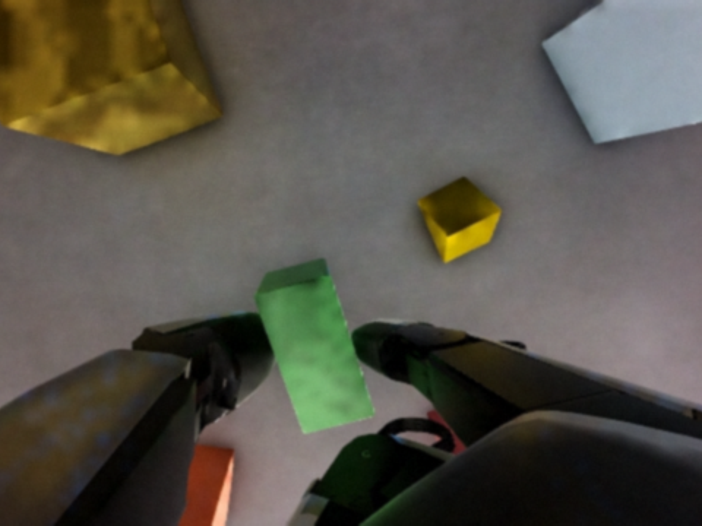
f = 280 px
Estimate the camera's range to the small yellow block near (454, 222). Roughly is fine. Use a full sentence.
The distance between the lens and the small yellow block near (454, 222) is 6 inches.
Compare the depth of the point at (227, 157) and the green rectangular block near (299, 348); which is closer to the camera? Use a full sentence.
Between the point at (227, 157) and the green rectangular block near (299, 348), the one more in the foreground is the green rectangular block near (299, 348).
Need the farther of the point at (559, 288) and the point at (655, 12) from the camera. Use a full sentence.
Depth comparison of the point at (559, 288) and the point at (655, 12): the farther is the point at (559, 288).
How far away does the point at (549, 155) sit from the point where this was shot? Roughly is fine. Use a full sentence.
From where the picture was taken, the point at (549, 155) is about 7 inches away.
